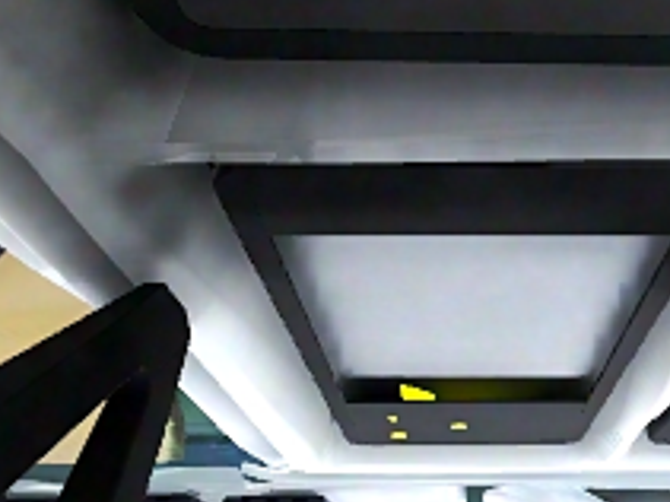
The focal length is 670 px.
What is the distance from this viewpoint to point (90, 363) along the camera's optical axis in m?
0.097

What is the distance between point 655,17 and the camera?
0.060m

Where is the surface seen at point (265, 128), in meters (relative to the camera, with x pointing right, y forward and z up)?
(-0.007, 0.078, 0.014)

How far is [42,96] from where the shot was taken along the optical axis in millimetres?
76

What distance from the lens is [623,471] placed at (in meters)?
0.229

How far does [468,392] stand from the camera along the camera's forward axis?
0.206 m

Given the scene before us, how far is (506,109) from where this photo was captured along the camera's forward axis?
0.073m

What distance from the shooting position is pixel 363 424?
21.2 cm

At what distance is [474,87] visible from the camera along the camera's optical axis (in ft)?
0.243

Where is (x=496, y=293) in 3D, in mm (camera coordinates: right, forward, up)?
(35, 142, -8)

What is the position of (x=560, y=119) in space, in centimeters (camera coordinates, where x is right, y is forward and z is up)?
(2.6, 7.2, 1.5)

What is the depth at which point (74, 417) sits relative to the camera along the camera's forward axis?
9.6 cm
